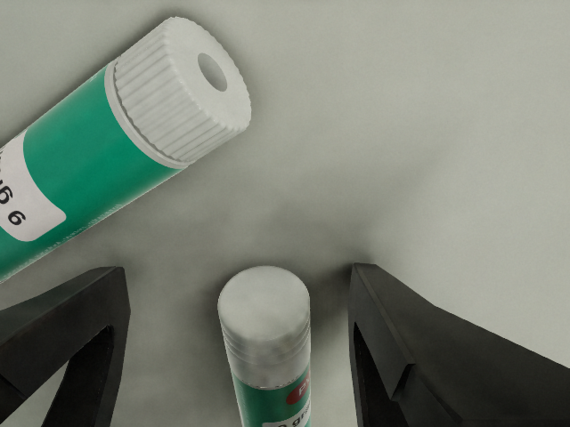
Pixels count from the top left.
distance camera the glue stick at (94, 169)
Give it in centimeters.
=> 8.7 centimetres
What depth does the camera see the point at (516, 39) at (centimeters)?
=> 9.3 centimetres
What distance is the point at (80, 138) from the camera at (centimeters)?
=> 8.6 centimetres
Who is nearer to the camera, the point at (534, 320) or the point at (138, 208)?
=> The point at (138, 208)
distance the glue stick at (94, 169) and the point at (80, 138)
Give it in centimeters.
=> 0.5 centimetres
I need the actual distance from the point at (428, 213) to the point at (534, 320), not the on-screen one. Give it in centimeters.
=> 5.1 centimetres
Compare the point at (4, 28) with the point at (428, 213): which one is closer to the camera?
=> The point at (4, 28)
